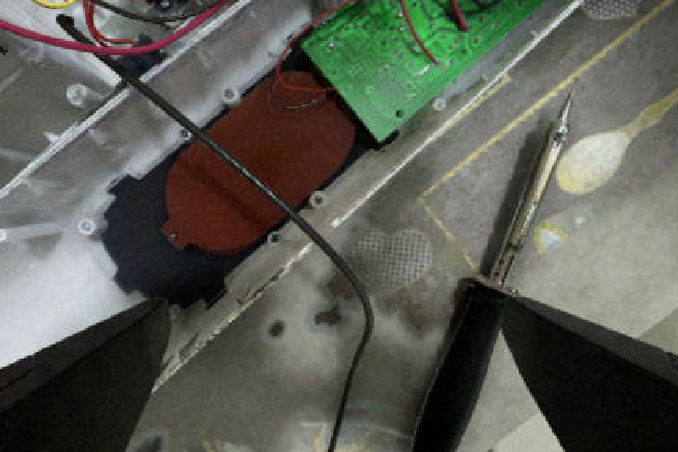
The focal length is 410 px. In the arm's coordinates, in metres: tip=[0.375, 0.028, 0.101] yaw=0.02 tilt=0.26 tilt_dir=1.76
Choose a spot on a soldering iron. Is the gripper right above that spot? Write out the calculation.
Soldering iron: at (454, 405)
Going straight down, the gripper lands at: (332, 253)
Error right in the picture ≈ 0.061 m
Error up in the picture ≈ -0.073 m
Picture right, in the arm's axes = (cos(yaw), sin(yaw)) = (cos(0.02), sin(0.02)) = (1.000, 0.020)
Picture up, in the arm's axes = (-sin(yaw), cos(yaw)) = (-0.020, 1.000)
Move = error right × picture right + error up × picture up = 0.061 × (1.000, 0.020) + (-0.073) × (-0.020, 1.000) = (0.062, -0.072) m
Target = tip + move = (0.375, 0.028) + (0.062, -0.072) = (0.437, -0.044) m
Length of the move = √(0.062² + (-0.072)²) = 0.095 m
Lined up (within 0.02 m)? 0.095 ≥ 0.02, so no
